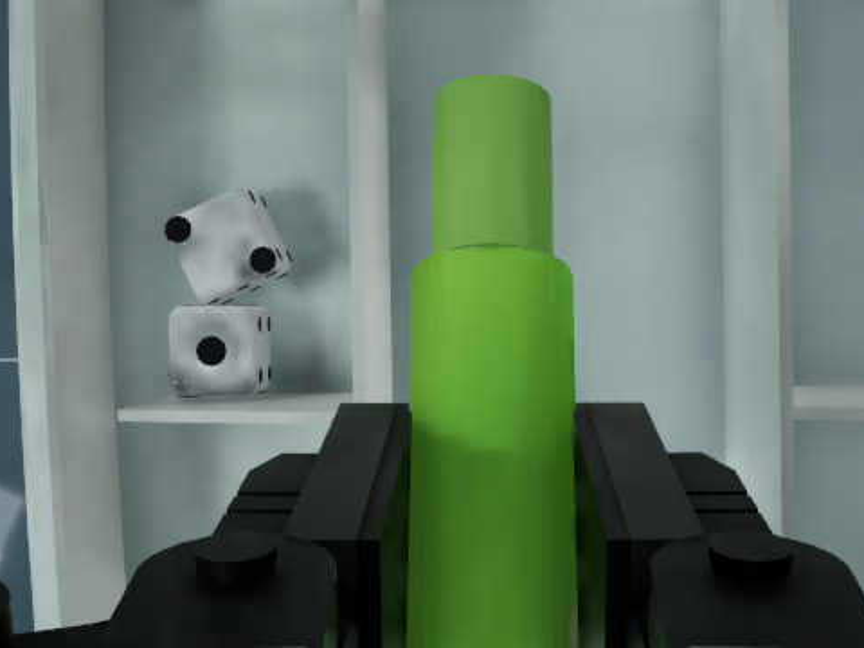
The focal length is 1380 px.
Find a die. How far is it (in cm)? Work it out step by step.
Pixel: (215, 233)
Endpoints: (182, 268), (274, 225)
Span in pixels = sqrt((274 - 182)^2 + (268 - 225)^2) = 102 px
Physical span: about 1.5 cm
Depth = focal length * physical span / span in pixels = 1380 * 1.5 / 102 = 20.3 cm
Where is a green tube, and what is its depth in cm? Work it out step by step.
Pixel: (506, 297)
Endpoints: (410, 360), (574, 360)
Span in pixels = 574 - 410 = 164 px
Physical span: about 1.4 cm
Depth = focal length * physical span / span in pixels = 1380 * 1.4 / 164 = 11.8 cm
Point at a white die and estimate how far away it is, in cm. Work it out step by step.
Pixel: (222, 344)
Endpoints: (169, 352), (269, 348)
Span in pixels = sqrt((269 - 169)^2 + (352 - 348)^2) = 100 px
Physical span: about 1.5 cm
Depth = focal length * physical span / span in pixels = 1380 * 1.5 / 100 = 20.7 cm
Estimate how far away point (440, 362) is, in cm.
11.7
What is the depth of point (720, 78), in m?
0.21
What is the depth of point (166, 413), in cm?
17.8
